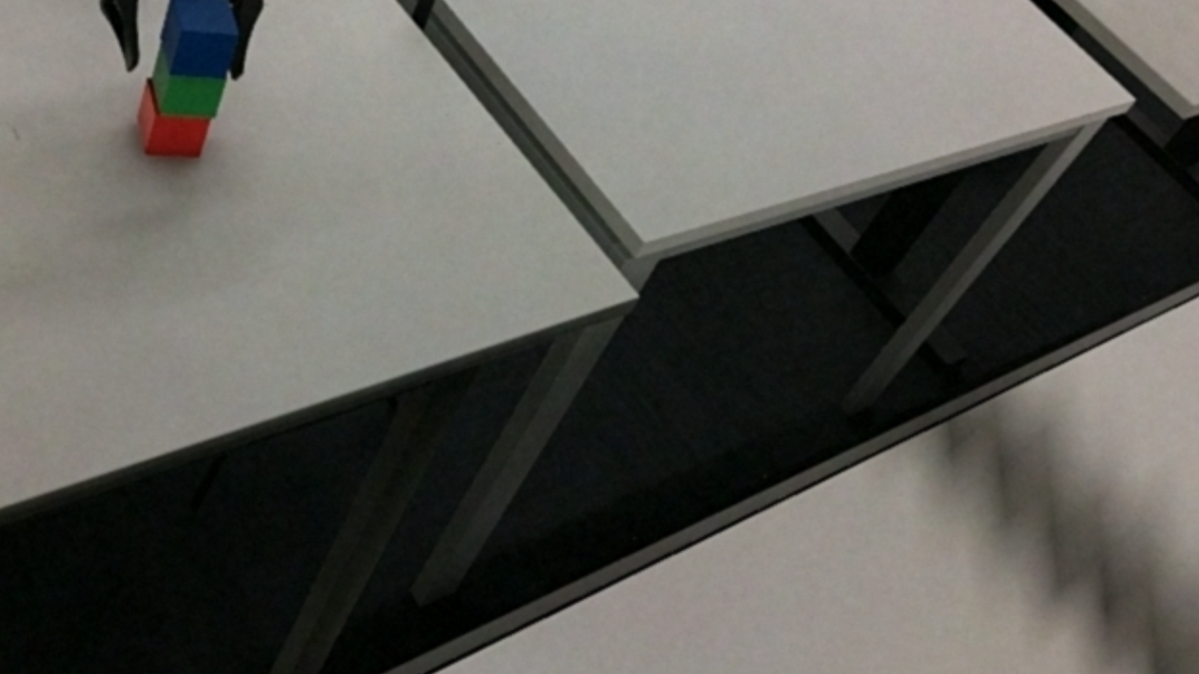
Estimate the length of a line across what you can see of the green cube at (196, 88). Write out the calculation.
True size: about 6.7 cm
Endpoints: (152, 76), (221, 96)
Apparent size = sqrt((221 - 152)^2 + (96 - 76)^2) = 72 px
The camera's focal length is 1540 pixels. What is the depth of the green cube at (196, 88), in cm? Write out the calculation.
Depth = focal length * true size / apparent size = 1540 * 6.7 / 72 = 143.3 cm
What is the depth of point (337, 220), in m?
1.43
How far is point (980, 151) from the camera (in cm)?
197.1
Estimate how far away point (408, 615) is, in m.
2.04
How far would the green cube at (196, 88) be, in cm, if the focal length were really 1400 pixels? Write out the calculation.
Depth = focal length * true size / apparent size = 1400 * 6.7 / 72 = 130.3 cm
